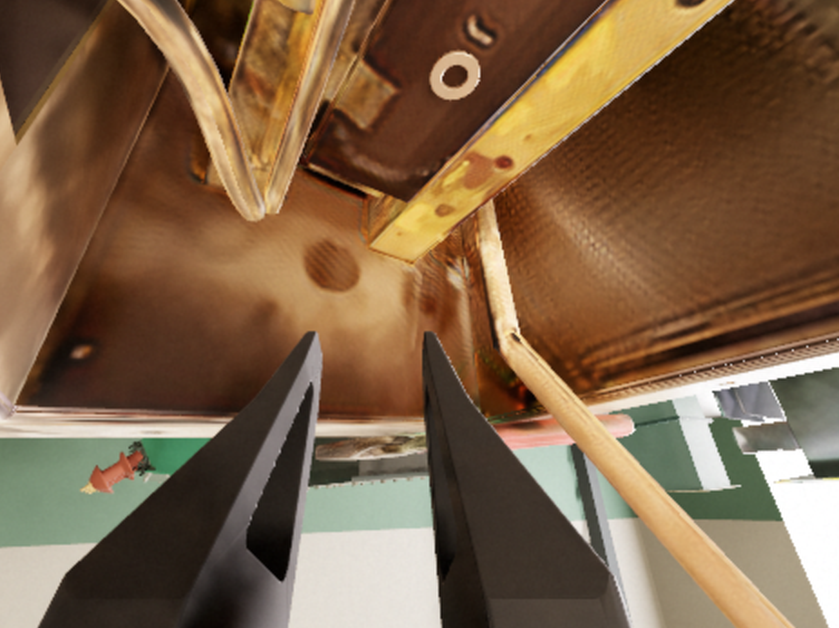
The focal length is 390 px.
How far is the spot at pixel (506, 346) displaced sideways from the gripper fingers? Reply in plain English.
The side-to-side move that centers the gripper on the spot at pixel (506, 346) is 7.4 centimetres right.
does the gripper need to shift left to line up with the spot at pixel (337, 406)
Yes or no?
yes
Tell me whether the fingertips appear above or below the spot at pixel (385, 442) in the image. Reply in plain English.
In the image, the fingertips are above the spot at pixel (385, 442).
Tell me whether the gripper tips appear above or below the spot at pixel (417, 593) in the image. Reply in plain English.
The gripper tips appear above the spot at pixel (417, 593) in the image.
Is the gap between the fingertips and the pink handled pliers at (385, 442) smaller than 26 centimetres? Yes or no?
yes
